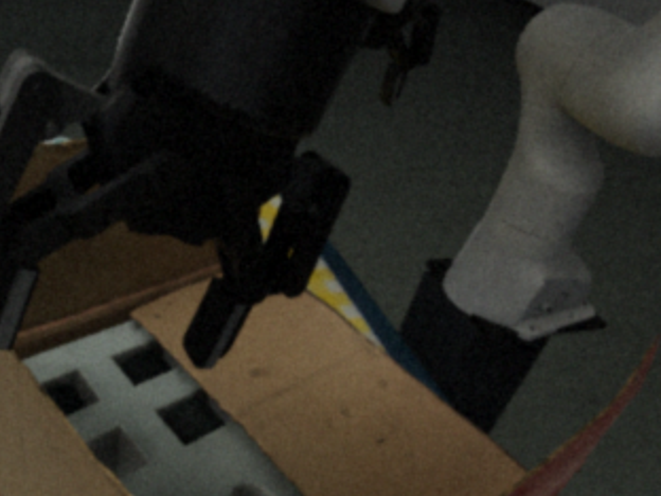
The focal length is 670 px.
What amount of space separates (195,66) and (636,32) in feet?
2.345

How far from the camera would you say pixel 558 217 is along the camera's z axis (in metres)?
0.891

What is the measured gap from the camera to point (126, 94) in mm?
208

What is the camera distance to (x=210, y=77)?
7.82 inches

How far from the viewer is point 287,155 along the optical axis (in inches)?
9.99

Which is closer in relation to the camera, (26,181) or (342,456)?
(26,181)

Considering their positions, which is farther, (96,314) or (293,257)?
(96,314)

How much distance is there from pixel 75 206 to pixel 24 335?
331 millimetres

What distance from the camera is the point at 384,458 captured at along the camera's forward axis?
49.4 centimetres

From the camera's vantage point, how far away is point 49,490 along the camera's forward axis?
299 millimetres

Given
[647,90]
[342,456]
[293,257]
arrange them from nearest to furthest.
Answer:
[293,257] < [342,456] < [647,90]

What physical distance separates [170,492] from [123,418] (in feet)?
0.233

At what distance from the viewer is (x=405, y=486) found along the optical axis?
47.9cm

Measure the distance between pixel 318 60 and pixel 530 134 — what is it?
0.719 m

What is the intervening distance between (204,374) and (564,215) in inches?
21.86

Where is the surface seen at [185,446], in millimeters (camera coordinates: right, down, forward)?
(-108, 148, 478)

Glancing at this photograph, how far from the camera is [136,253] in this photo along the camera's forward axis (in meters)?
0.546

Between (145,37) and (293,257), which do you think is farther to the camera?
(293,257)

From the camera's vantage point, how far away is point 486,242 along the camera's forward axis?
3.111 feet

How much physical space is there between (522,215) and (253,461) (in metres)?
0.553

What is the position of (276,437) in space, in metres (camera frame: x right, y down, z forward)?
(-0.040, 0.139, 0.479)

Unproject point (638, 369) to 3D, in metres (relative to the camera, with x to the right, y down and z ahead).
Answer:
(0.164, 0.067, 0.391)

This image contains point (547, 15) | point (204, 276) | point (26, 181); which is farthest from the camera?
point (547, 15)
